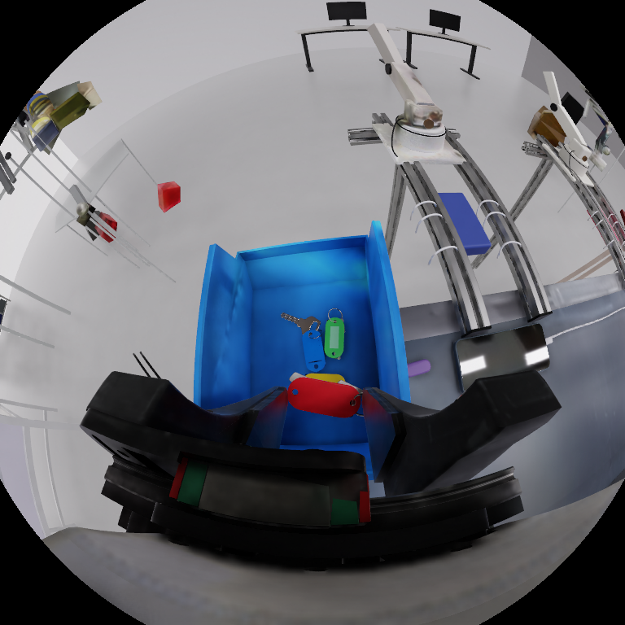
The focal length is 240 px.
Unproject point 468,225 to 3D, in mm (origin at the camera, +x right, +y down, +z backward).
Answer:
(228, -127, -291)

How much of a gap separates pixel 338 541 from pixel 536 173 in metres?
0.969

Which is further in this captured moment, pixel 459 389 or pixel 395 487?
pixel 459 389

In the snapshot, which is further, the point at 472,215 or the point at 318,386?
the point at 472,215

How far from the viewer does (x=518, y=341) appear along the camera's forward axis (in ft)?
0.770

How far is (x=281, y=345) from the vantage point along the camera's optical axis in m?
0.288

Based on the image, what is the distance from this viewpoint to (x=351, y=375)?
0.265 metres

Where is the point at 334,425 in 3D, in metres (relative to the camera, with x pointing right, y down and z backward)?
(0.024, 0.124, -0.248)

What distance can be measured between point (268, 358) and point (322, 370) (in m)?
0.066

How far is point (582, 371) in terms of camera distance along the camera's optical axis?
0.663 ft

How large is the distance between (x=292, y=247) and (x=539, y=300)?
337 mm

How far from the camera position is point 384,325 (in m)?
0.202

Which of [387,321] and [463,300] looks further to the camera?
[463,300]

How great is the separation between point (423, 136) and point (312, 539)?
1.526ft

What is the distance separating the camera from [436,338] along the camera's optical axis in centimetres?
26.6

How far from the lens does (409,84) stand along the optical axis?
10.57 inches

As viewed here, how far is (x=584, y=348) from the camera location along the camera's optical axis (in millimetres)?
211
